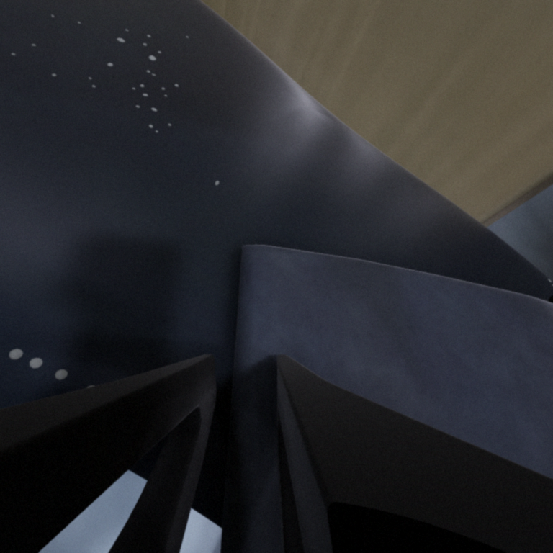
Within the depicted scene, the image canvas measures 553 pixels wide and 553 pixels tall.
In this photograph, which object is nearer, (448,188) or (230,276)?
(230,276)

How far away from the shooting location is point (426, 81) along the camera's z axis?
0.257m

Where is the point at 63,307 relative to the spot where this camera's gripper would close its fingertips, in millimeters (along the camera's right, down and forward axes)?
(-54, -20, 1)

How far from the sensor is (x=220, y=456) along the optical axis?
7.1 centimetres

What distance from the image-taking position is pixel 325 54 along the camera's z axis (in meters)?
0.281

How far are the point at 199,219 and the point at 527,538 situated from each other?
0.368ft

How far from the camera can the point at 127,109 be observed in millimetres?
128

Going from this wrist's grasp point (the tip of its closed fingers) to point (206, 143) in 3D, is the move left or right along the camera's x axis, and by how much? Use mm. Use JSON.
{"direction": "left", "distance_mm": 29}

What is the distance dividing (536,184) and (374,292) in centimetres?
30.8

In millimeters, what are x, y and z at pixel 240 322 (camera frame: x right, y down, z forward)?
(-12, 15, 84)

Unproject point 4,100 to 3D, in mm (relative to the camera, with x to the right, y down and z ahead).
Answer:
(-112, -73, 105)

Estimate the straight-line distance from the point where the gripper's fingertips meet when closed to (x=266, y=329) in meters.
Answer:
0.015

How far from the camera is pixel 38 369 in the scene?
0.218 ft

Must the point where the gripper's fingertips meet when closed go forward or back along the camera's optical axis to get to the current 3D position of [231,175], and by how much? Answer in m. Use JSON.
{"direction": "forward", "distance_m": 0.056}

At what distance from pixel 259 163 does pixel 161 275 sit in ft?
0.293

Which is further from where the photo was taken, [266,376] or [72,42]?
[72,42]

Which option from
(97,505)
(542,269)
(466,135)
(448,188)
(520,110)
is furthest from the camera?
(542,269)

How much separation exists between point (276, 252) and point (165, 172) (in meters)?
0.065

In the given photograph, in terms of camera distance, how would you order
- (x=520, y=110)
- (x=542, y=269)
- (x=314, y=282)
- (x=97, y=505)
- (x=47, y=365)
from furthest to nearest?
(x=542, y=269), (x=97, y=505), (x=520, y=110), (x=314, y=282), (x=47, y=365)

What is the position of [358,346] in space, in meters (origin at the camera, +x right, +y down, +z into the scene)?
(0.028, 0.024, 0.085)

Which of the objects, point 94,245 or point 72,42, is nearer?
point 94,245

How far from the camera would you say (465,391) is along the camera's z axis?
0.089 metres

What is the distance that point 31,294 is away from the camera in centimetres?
7.3

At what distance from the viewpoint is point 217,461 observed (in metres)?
0.071

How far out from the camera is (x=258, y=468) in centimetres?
6.3
